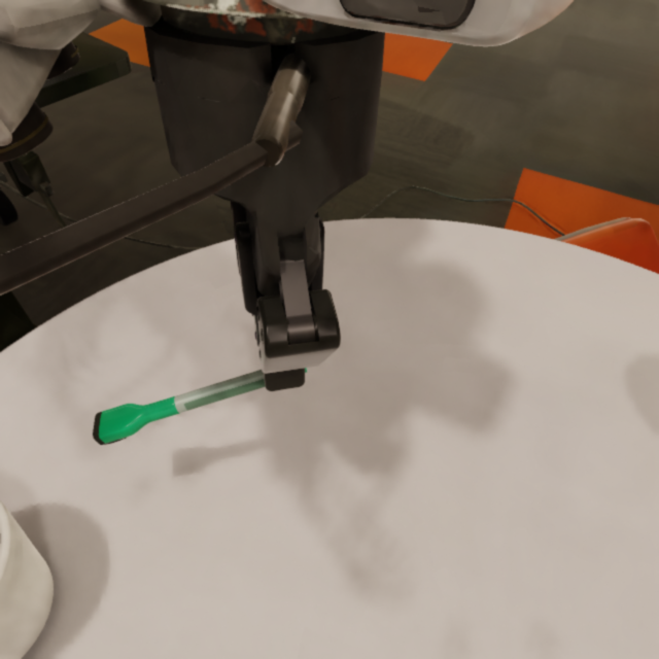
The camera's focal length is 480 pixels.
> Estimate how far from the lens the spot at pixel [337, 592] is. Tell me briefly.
12.1 in or so.
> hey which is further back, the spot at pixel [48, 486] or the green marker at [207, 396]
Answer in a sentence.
The spot at pixel [48, 486] is further away.
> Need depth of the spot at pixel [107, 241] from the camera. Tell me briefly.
Close to 3.1 in.
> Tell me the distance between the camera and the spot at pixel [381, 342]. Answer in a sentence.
It's 17.4 in away.
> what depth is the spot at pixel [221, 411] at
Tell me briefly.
15.2 in from the camera.
